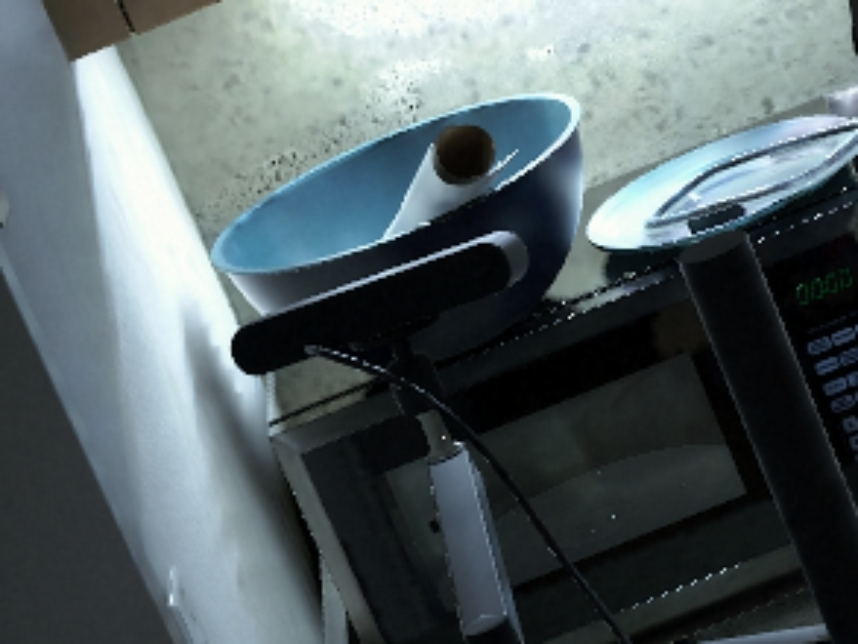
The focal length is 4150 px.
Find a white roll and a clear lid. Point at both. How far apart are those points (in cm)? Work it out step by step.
White roll: at (429, 194), depth: about 294.6 cm
Clear lid: at (762, 174), depth: about 317.2 cm
Gap in the image plane: about 23.9 cm
Depth gap = 317.2 - 294.6 = 22.6 cm
Straight-line distance = sqrt(gap in the image plane^2 + depth gap^2) = sqrt(23.9^2 + 22.6^2) = 32.9 cm
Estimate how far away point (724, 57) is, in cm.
337.7
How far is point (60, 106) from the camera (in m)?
2.88
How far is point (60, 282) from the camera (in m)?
2.57
